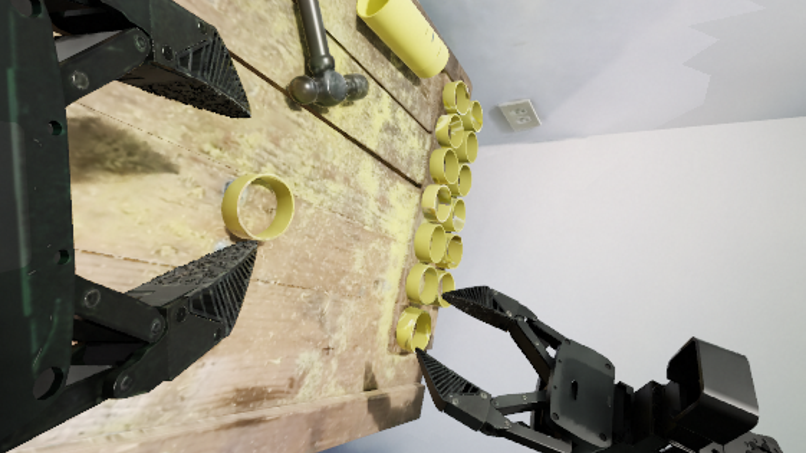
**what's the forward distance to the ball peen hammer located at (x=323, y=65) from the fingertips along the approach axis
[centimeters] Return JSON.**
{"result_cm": 12.0}

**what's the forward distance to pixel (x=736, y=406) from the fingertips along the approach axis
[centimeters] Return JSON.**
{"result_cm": 3.7}

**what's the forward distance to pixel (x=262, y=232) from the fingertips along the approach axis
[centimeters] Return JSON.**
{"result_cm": 8.7}

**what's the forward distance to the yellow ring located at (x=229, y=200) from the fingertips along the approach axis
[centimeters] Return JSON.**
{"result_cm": 5.3}

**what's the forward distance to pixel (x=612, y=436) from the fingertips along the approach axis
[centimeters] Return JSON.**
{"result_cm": 11.2}

